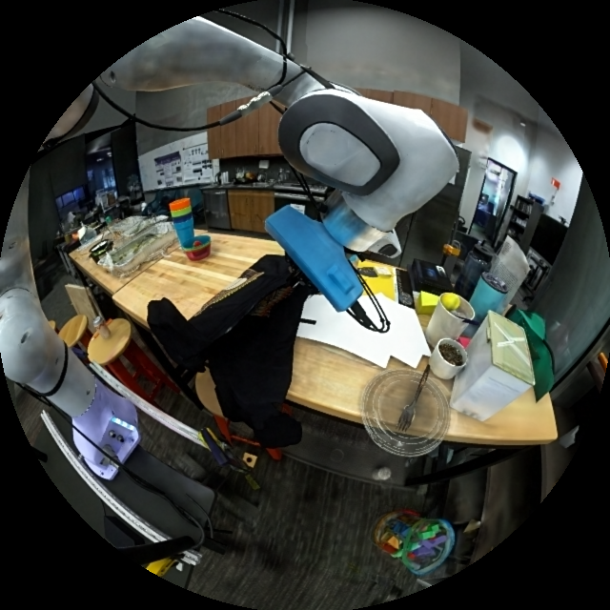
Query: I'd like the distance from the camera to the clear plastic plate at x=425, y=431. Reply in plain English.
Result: It's 0.294 m away.
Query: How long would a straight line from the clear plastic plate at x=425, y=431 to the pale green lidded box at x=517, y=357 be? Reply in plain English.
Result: About 0.217 m apart.
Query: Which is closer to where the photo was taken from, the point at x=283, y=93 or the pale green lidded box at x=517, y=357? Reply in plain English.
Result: It looks like the point at x=283, y=93 is nearer.
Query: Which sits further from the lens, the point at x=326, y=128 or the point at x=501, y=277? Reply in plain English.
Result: The point at x=501, y=277 is farther.
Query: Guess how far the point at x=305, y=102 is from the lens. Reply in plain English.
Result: 0.115 m.
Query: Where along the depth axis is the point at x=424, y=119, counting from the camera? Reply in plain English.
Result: Maybe 0.112 m.
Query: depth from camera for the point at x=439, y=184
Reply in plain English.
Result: Its depth is about 0.155 m.
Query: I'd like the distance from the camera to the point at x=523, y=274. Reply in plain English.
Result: 0.393 m, roughly.
